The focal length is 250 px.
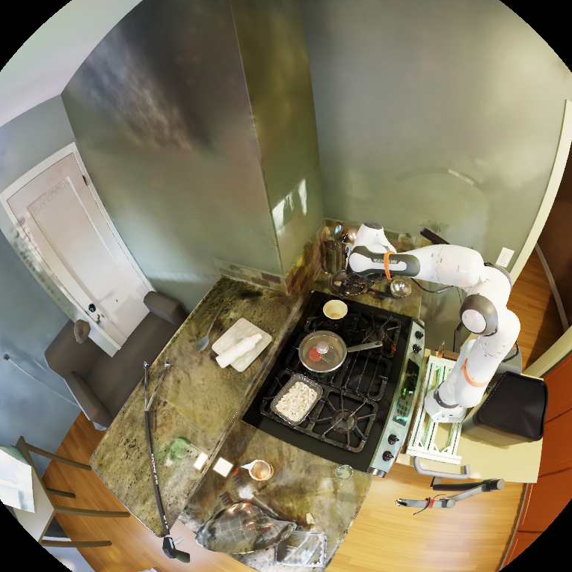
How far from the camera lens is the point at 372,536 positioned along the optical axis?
0.973 m

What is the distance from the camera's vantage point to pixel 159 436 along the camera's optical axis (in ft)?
2.428

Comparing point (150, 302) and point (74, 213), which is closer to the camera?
point (74, 213)

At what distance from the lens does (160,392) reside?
87.4 cm

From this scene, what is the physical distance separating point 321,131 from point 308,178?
0.829 feet

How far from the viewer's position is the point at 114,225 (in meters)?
1.584

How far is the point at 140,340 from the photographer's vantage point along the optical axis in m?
1.882

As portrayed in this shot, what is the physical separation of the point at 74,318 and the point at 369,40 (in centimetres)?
247.1

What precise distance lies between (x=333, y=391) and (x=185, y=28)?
4.747 feet

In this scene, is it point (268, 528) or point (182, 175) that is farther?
point (182, 175)

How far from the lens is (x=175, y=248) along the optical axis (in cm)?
137.7

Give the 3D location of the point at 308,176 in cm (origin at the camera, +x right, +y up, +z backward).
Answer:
(10.4, 50.6, -106.1)

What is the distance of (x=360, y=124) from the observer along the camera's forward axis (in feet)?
2.961

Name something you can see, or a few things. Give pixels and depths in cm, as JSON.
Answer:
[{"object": "stovetop grate", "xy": [350, 345], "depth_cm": 108.8}, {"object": "round cream dish", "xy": [333, 308], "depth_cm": 118.7}, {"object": "black storage container", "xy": [505, 409], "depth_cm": 61.8}]

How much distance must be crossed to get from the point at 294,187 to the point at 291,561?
148.8cm

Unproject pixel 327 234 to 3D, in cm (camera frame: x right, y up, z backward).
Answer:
(24.8, 31.0, -144.4)

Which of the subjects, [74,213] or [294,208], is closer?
[294,208]

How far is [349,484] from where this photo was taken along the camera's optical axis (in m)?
0.688
